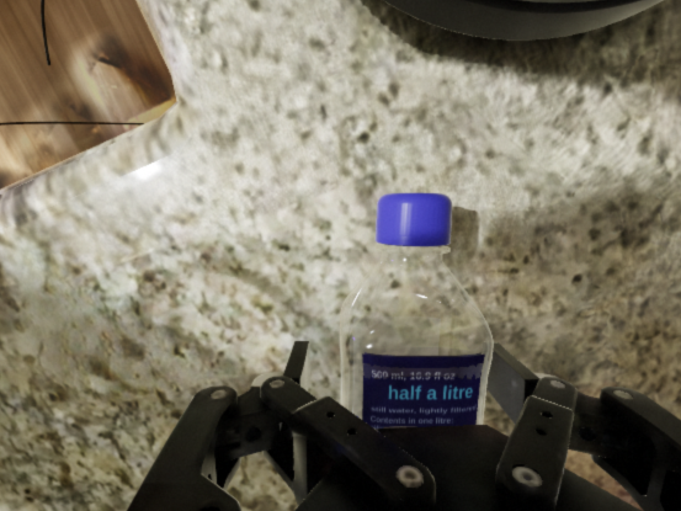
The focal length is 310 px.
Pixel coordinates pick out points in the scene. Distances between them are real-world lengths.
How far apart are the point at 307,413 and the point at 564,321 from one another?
159 millimetres

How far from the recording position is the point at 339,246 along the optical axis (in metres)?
0.164

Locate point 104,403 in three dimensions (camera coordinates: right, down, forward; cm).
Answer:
(-13.6, 8.6, 17.9)

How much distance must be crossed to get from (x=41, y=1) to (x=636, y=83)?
1.412m

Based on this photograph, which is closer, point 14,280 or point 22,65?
point 14,280

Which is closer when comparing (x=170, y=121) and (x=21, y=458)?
(x=170, y=121)

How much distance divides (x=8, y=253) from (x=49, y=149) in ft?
3.763

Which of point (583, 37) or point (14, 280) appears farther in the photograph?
point (14, 280)

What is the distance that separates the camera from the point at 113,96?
976 millimetres

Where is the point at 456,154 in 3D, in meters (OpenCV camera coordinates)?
(0.059, -0.050, 0.156)

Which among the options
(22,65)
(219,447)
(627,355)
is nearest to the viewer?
(219,447)

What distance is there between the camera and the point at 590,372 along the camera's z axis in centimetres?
17.1

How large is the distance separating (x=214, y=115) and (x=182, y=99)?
18 mm

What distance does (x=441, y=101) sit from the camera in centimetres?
15.3

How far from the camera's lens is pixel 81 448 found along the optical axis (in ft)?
0.603

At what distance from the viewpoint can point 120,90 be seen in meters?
0.973

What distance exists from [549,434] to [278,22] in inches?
7.47

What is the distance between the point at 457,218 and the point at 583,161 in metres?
0.068

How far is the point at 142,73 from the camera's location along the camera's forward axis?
3.167 ft

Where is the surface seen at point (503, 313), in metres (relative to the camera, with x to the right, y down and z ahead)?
(0.091, 0.033, 0.167)

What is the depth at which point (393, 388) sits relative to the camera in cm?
10.9

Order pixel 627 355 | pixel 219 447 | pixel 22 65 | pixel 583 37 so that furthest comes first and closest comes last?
pixel 22 65 > pixel 627 355 > pixel 583 37 > pixel 219 447

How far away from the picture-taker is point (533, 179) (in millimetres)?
157
